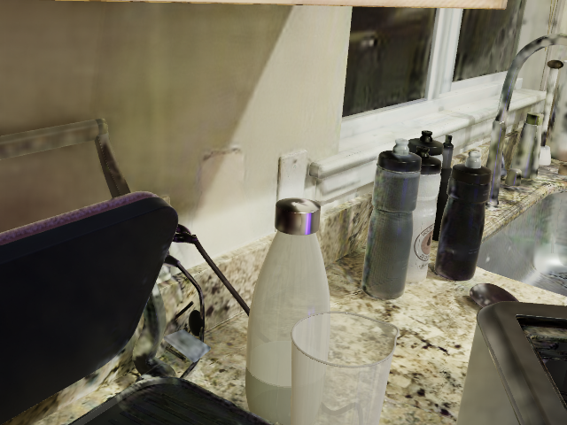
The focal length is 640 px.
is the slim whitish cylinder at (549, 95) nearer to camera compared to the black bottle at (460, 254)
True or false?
False.
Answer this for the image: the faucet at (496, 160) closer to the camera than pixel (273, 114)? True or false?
False.
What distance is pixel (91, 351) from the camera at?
Approximately 635 mm.
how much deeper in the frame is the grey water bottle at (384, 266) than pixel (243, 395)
Approximately 234 mm.
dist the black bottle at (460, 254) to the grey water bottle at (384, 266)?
Approximately 170 mm.
